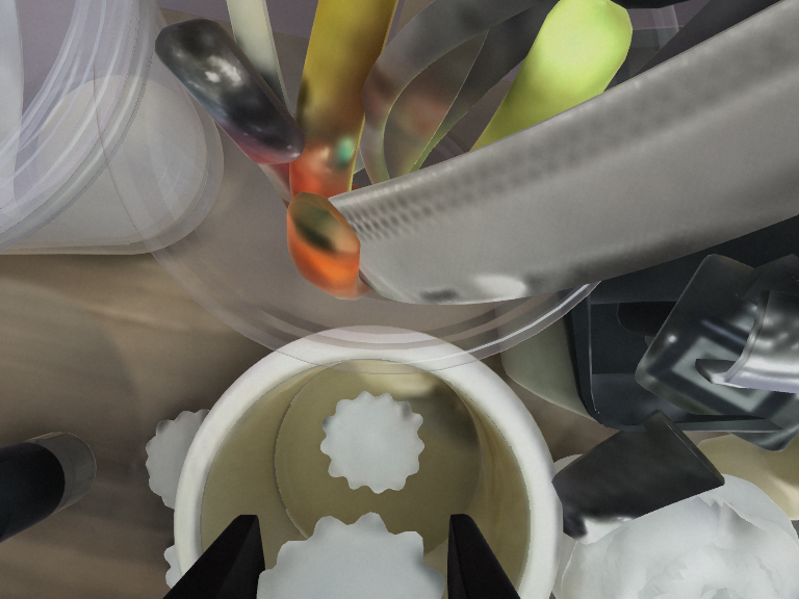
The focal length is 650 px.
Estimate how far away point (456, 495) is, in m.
0.197
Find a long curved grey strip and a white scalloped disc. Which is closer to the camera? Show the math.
Long curved grey strip: at (584, 177), depth ~ 8.5 cm
White scalloped disc: at (370, 424), depth ~ 19.7 cm
Comparison: 8.5 < 19.7
Closer: long curved grey strip
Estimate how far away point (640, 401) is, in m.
0.137
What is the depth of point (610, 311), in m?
0.203
